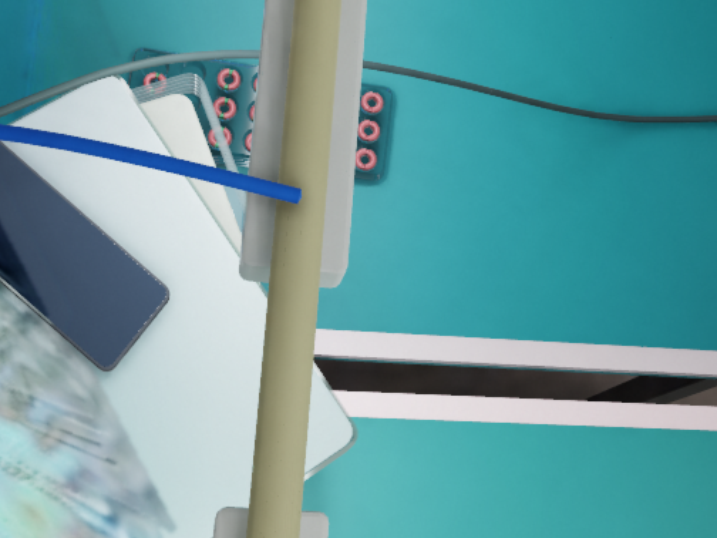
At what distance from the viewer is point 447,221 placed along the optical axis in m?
1.341

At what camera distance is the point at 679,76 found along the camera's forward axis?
55.39 inches

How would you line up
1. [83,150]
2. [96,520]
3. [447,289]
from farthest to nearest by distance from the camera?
1. [447,289]
2. [96,520]
3. [83,150]

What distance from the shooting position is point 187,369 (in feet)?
3.373

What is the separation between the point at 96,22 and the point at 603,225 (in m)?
0.570

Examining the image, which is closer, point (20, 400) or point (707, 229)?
point (20, 400)

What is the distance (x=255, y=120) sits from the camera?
74.3 cm

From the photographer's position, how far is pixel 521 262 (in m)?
1.341

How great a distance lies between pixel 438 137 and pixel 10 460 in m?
0.573

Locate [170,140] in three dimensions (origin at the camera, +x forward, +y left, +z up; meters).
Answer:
(1.111, 0.160, 0.110)

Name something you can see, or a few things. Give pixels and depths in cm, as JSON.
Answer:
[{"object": "blue air hose", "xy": [7, 131], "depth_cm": 70.2}, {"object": "dark grey cable", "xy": [545, 104], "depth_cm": 130.9}]

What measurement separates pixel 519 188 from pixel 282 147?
672mm

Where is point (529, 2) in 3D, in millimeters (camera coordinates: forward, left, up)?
(1404, -189, 296)

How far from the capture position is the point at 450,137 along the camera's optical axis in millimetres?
1360

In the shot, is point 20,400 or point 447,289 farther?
point 447,289

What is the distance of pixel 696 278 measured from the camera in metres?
1.360

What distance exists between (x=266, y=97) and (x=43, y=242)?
1.147 ft

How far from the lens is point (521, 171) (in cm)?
136.2
